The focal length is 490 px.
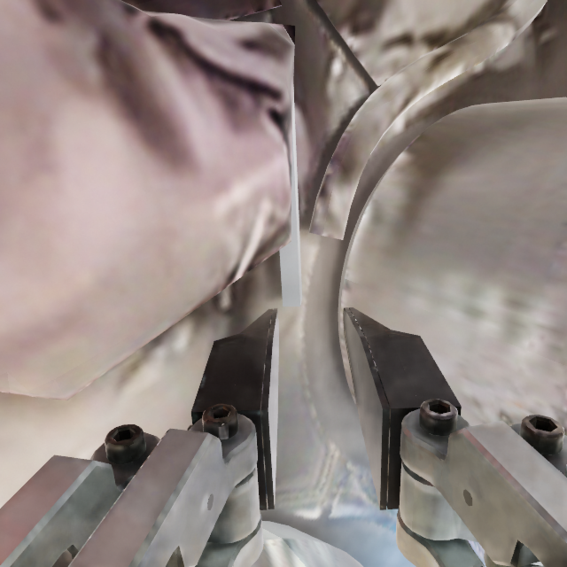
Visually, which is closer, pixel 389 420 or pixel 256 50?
pixel 389 420

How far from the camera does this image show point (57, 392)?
11.9 cm

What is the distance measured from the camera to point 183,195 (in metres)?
0.11

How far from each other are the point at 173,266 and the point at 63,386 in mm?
39

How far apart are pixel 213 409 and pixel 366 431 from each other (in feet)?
0.13

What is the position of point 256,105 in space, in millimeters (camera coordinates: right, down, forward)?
(-6, -41, 113)

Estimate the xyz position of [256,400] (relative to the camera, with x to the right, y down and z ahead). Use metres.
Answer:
(-0.004, 0.019, 0.081)

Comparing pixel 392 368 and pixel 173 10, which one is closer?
pixel 392 368

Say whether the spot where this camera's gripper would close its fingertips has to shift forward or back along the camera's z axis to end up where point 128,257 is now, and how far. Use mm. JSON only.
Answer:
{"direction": "back", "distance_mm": 33}

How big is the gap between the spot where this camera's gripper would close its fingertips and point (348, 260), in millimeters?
42

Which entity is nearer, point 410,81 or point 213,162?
point 213,162

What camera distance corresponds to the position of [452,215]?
14.2 cm

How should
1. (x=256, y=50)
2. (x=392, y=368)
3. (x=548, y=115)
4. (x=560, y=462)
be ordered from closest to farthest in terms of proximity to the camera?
(x=560, y=462) → (x=392, y=368) → (x=256, y=50) → (x=548, y=115)

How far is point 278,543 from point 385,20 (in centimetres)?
17.6

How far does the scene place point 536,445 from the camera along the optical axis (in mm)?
64

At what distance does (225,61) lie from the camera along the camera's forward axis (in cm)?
10.6

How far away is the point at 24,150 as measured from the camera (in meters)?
0.09

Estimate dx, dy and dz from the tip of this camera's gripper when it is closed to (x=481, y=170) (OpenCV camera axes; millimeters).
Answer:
(50, -42, 4)

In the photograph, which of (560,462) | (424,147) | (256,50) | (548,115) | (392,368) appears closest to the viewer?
(560,462)

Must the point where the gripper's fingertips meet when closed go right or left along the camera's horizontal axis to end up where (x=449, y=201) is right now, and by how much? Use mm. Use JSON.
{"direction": "right", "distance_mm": 41}

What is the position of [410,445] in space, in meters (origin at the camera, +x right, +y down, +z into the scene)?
(0.018, 0.023, 0.069)

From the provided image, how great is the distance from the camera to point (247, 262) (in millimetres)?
139

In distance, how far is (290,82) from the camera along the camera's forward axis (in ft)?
0.43

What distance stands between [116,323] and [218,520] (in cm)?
5.7

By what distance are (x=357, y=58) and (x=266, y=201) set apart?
2.66 inches

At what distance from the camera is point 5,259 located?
0.09 meters

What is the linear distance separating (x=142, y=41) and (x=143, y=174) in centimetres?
2.6
